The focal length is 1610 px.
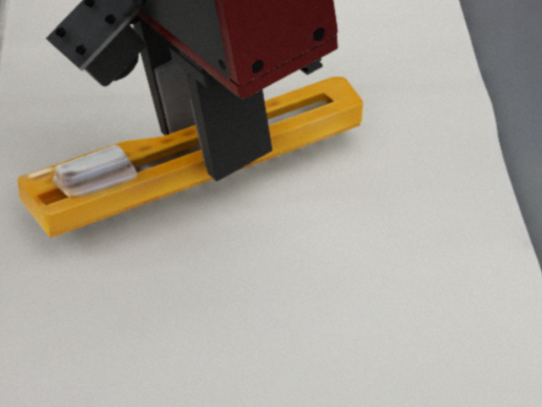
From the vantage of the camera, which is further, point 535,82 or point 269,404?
point 535,82

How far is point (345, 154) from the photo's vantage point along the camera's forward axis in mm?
710

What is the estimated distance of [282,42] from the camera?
1.863 ft

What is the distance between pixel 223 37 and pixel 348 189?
0.148 m

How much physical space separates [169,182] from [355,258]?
3.22 inches

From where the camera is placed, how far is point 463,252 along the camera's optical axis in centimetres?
65.2

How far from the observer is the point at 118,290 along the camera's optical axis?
0.633 meters

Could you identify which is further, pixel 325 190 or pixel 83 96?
pixel 83 96

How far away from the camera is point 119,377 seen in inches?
23.29

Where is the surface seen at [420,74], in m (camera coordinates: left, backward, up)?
(-0.071, -0.764, 0.061)

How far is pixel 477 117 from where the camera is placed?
0.733 metres

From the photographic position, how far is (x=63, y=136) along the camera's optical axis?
2.370 feet

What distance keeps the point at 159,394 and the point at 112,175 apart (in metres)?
0.107

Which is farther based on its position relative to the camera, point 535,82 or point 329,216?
point 535,82

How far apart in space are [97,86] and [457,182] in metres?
0.180

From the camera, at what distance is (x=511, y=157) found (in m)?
0.718

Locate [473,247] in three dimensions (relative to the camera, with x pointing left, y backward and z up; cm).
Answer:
(-8.2, -65.4, -1.8)
